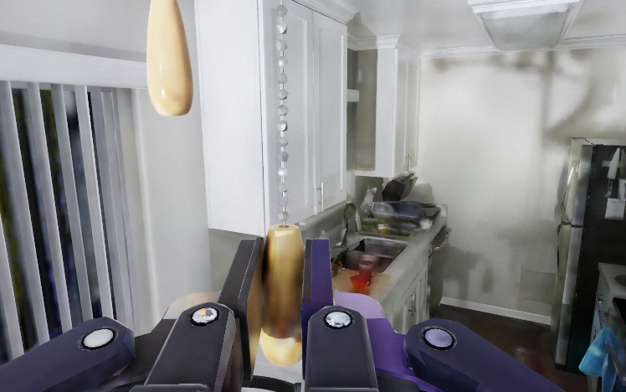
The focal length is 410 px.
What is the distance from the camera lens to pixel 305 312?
0.296ft

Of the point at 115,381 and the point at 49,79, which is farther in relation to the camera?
the point at 49,79

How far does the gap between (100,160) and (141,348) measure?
1.532 meters

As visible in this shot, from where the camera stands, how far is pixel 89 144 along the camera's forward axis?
1.367m

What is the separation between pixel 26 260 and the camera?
1261 mm

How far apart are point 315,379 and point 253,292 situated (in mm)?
38

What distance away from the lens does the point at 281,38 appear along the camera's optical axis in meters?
0.108

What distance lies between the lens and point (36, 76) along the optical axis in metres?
1.116

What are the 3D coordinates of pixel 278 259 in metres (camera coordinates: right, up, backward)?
(-0.010, -0.018, -0.113)

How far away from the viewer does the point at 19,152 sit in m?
1.162

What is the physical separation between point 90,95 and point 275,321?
1527 millimetres

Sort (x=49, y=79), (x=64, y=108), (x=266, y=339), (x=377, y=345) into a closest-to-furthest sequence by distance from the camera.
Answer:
(x=377, y=345) < (x=266, y=339) < (x=49, y=79) < (x=64, y=108)

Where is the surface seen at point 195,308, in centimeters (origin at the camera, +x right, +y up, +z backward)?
(-2.4, -2.3, -8.5)

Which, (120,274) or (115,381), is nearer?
(115,381)

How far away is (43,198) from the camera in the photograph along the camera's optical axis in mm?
1294

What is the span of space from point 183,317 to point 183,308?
12 mm

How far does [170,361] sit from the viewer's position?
0.071 meters

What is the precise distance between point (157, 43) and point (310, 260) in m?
0.096

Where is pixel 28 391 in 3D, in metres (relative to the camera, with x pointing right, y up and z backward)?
(-0.045, -0.031, -0.065)

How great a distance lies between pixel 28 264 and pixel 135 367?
57.70 inches

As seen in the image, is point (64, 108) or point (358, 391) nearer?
point (358, 391)

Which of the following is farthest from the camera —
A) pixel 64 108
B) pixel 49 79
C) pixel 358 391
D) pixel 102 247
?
pixel 102 247

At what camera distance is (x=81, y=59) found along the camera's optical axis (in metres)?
1.222
